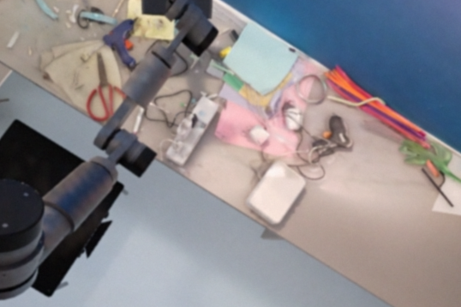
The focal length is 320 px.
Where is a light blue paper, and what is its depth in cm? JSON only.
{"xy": [274, 58], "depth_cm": 92.2}
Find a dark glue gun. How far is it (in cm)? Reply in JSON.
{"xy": [336, 124], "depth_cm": 90.6}
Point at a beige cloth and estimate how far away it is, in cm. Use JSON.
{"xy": [52, 63], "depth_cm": 85.6}
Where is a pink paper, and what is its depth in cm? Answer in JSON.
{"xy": [241, 118], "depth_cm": 90.2}
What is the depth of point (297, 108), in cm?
92.4
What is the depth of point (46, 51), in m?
0.867
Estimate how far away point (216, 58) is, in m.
0.903
